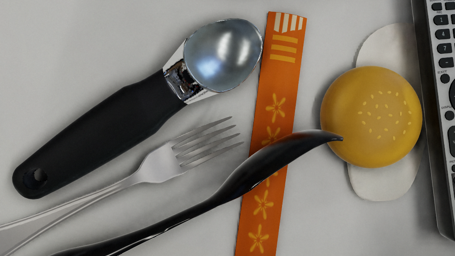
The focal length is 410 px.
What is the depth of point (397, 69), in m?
0.295
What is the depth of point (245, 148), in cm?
28.3
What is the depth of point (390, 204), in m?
0.294
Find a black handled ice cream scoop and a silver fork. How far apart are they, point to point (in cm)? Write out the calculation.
Black handled ice cream scoop: at (201, 60), depth ≈ 26.8 cm
Silver fork: at (19, 235), depth ≈ 26.2 cm
Difference in the image plane ≈ 16.3 cm
Depth difference = 26.8 − 26.2 = 0.6 cm
Straight-line distance = √(difference in the image plane² + depth difference²) = √(16.3² + 0.6²) = 16.3 cm
